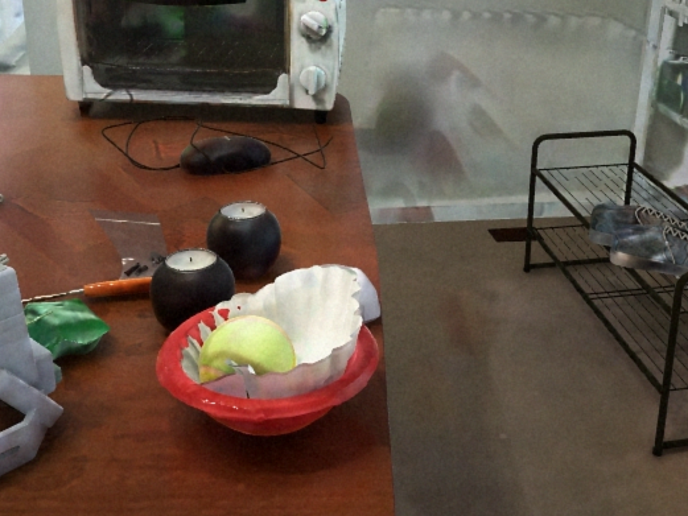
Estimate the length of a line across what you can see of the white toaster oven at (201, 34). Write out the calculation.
True span ≈ 37.5 cm
Opposite edges: (56, 30), (345, 38)
Span in the image = sqrt((345 - 56)^2 + (38 - 30)^2) = 289 px
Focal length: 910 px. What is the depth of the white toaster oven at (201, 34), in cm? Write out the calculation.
Depth = focal length * true span / span in the image = 910 * 37.5 / 289 = 118.1 cm
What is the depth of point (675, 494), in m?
1.70
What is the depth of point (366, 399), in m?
0.65
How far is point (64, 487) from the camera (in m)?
0.56
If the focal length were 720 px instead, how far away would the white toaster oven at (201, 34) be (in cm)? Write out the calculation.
Depth = focal length * true span / span in the image = 720 * 37.5 / 289 = 93.4 cm
